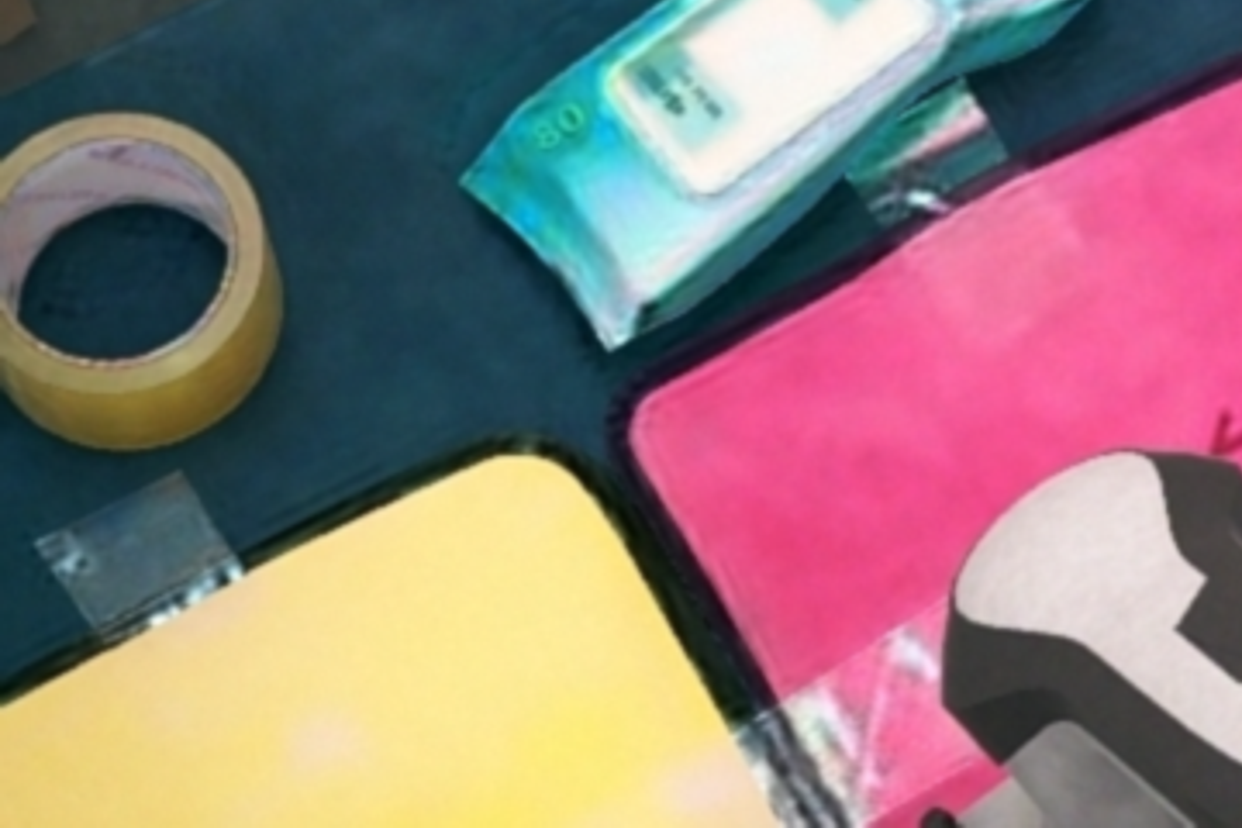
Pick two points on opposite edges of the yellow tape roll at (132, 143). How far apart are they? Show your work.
Physical span ≈ 11.0 cm
Edges: (141, 114), (141, 447)
Apparent span = 447 − 114 = 333 px
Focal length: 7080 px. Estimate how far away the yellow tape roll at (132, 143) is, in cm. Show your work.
Distance from the camera = focal length × physical span ÷ apparent span = 7080 × 11.0 ÷ 333 = 233.9 cm
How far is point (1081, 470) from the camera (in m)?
1.861
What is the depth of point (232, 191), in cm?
232.8
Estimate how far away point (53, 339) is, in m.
2.363
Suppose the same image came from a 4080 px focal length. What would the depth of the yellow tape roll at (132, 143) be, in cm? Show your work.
Distance from the camera = focal length × physical span ÷ apparent span = 4080 × 11.0 ÷ 333 = 134.8 cm
